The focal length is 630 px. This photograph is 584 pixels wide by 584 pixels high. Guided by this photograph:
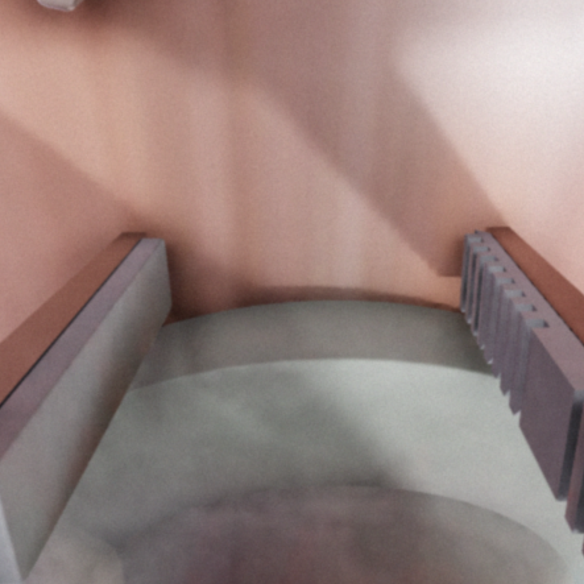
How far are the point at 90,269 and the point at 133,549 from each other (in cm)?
5.9

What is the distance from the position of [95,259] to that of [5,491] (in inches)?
1.69

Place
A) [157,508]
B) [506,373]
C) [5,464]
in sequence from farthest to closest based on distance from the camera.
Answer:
[157,508] > [506,373] > [5,464]

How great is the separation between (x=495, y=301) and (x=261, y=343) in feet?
0.122

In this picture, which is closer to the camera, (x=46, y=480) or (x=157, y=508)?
(x=46, y=480)

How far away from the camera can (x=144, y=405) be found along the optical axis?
100mm

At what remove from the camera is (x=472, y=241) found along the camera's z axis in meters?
0.091

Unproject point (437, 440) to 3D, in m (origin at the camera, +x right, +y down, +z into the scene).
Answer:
(0.024, 0.024, 0.101)

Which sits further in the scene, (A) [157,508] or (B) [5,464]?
(A) [157,508]

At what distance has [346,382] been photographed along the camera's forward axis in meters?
0.095

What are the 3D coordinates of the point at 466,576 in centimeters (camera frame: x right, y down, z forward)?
(2.8, 4.6, 10.0)

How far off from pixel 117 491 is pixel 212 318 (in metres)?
0.035

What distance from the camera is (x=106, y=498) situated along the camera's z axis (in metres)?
0.112

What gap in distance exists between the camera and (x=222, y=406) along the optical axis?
0.324ft

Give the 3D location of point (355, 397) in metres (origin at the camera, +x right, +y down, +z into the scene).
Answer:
(0.010, 0.016, 0.097)

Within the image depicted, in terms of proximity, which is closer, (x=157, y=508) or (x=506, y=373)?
(x=506, y=373)

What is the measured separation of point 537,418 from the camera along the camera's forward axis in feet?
0.202

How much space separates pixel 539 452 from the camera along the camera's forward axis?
0.200 ft

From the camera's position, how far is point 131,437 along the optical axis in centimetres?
10.3

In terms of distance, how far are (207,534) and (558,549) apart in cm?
6.7

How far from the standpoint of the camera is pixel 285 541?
103 mm

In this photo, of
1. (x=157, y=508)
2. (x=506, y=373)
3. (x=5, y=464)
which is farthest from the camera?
(x=157, y=508)
